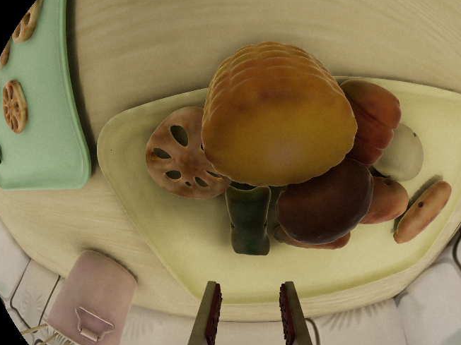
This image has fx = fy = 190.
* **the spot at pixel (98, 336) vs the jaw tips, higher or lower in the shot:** lower
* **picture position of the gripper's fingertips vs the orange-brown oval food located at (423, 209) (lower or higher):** lower
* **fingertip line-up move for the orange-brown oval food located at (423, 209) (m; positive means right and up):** 0.135, 0.047
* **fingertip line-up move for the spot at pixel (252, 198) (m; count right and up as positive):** 0.001, 0.063
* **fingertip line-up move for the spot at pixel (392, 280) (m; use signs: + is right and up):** 0.227, -0.114
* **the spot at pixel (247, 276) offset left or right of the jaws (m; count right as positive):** -0.003
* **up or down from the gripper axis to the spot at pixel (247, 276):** down
